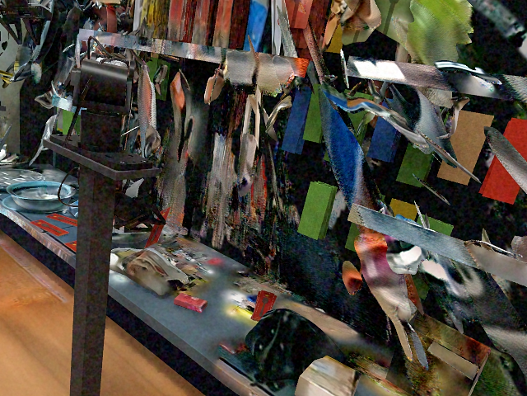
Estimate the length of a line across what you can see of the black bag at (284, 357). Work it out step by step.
Actual size ≈ 16.5 cm
Opposite edges: (265, 377), (316, 325)
Size in pixels = √((316 − 265)² + (377 − 325)²) = 73 px
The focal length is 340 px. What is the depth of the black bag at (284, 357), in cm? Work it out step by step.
Distance from the camera = focal length × actual size / size in pixels = 340 × 16.5 / 73 = 76.8 cm
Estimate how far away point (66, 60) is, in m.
1.333
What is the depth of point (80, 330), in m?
0.652
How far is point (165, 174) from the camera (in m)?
1.374
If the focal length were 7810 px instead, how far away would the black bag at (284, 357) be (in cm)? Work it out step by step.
Distance from the camera = focal length × actual size / size in pixels = 7810 × 16.5 / 73 = 1765.3 cm
